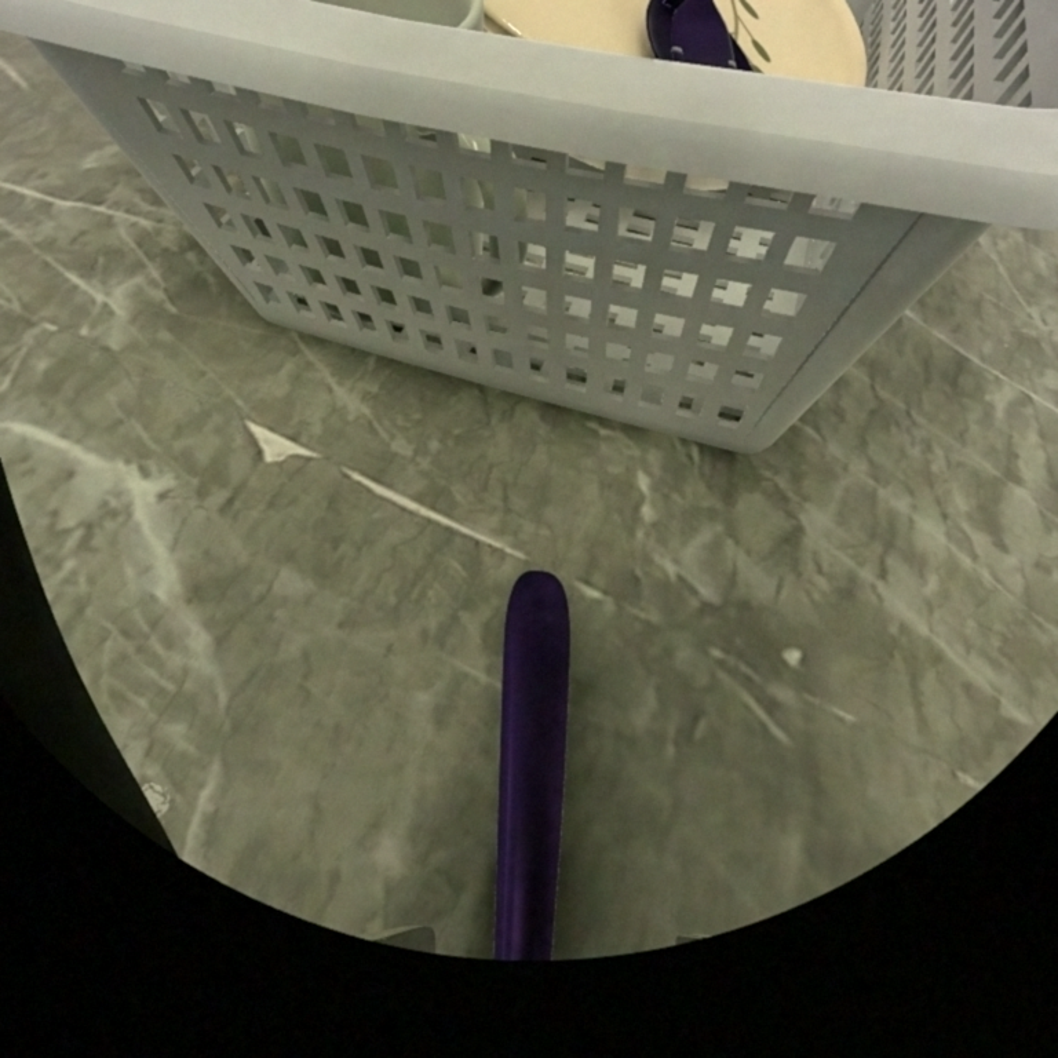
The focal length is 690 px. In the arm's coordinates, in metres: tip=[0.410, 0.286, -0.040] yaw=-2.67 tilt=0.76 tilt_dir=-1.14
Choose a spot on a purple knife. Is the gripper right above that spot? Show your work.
Purple knife: at (535, 841)
Spot straight below the gripper: (531, 926)
Gap right in the picture ≈ 0.001 m
Gap up in the picture ≈ 0.017 m
Picture right, in the arm's axes = (cos(yaw), sin(yaw)) = (cos(-2.67), sin(-2.67)) = (-0.891, -0.454)
Picture up, in the arm's axes = (-sin(yaw), cos(yaw)) = (0.454, -0.891)
Move = gap right × picture right + gap up × picture up = 0.001 × (-0.891, -0.454) + 0.017 × (0.454, -0.891) = (0.007, -0.016) m
Goal = tip + move = (0.410, 0.286) + (0.007, -0.016) = (0.417, 0.270) m
Length of the move = √(0.007² + (-0.016)²) = 0.017 m
Lined up (within 0.02 m)? 0.017 < 0.02, so yes
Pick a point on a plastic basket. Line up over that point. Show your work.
Plastic basket: at (927, 177)
Spot straight below the gripper: (531, 926)
Gap right in the picture ≈ 0.053 m
Gap up in the picture ≈ 0.091 m
Picture right, in the arm's axes = (cos(yaw), sin(yaw)) = (cos(-2.67), sin(-2.67)) = (-0.891, -0.454)
Picture up, in the arm's axes = (-sin(yaw), cos(yaw)) = (0.454, -0.891)
Move = gap right × picture right + gap up × picture up = 0.053 × (-0.891, -0.454) + 0.091 × (0.454, -0.891) = (-0.006, -0.105) m
Goal = tip + move = (0.410, 0.286) + (-0.006, -0.105) = (0.404, 0.181) m
Length of the move = √((-0.006)² + (-0.105)²) = 0.105 m
Lined up already (within 0.02 m)? 0.105 ≥ 0.02, so no
